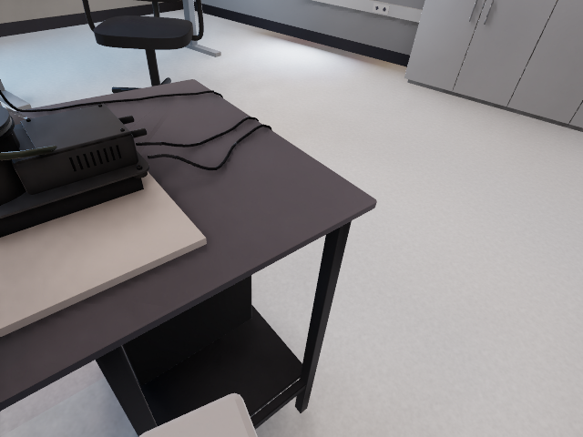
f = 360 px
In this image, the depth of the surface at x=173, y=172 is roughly 51 cm.
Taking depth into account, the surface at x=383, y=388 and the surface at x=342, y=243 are 67 cm apart.
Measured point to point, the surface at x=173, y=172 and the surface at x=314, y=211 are 21 cm apart.
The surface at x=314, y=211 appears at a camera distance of 46 cm.
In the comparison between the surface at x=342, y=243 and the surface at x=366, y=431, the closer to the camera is the surface at x=342, y=243.
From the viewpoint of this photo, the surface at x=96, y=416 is 91 cm away.
